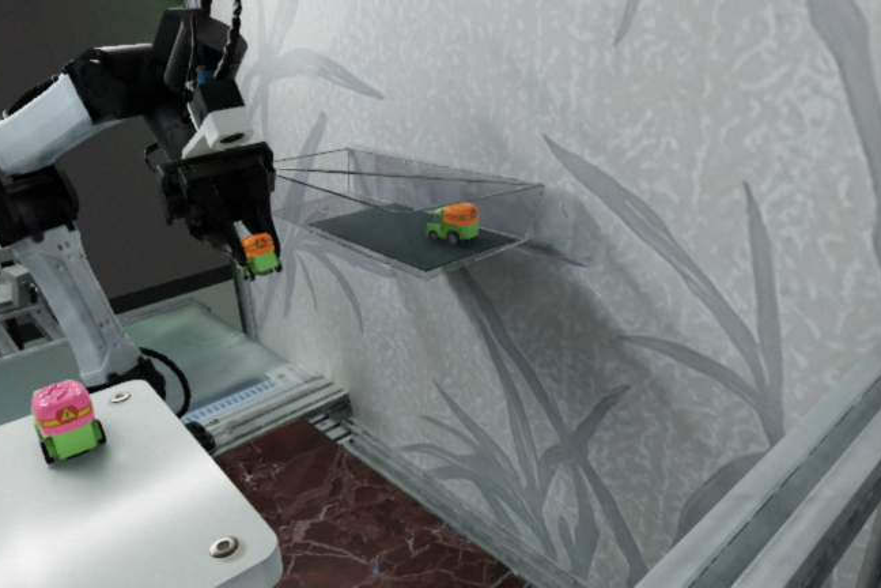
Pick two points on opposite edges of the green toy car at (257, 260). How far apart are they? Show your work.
True size ≈ 3.6 cm
Opposite edges: (249, 235), (262, 276)
Size in the image = √((262 − 249)² + (276 − 235)²) = 43 px
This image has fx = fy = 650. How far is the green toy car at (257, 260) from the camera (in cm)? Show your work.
Depth = focal length × true size / size in the image = 650 × 3.6 / 43 = 54.4 cm
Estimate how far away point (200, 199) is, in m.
0.548
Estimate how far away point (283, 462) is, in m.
0.895
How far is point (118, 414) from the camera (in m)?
0.372
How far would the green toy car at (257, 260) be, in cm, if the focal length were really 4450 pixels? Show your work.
Depth = focal length × true size / size in the image = 4450 × 3.6 / 43 = 372.6 cm
